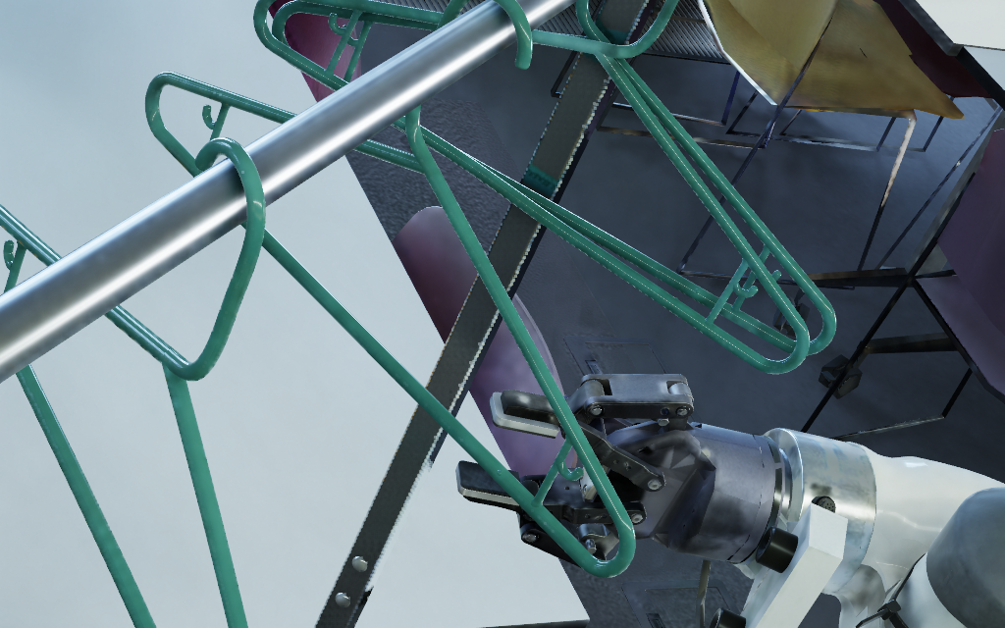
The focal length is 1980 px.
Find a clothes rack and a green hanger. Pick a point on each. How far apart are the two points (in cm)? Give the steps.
Clothes rack: at (136, 239), depth ≈ 73.2 cm
Green hanger: at (539, 513), depth ≈ 103.9 cm
Gap in the image plane ≈ 20.3 cm
Depth gap = 103.9 - 73.2 = 30.7 cm
Distance = sqrt(gap in the image plane^2 + depth gap^2) = sqrt(20.3^2 + 30.7^2) = 36.8 cm
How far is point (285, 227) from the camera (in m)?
2.287
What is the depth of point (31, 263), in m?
2.071
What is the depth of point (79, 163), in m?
2.234
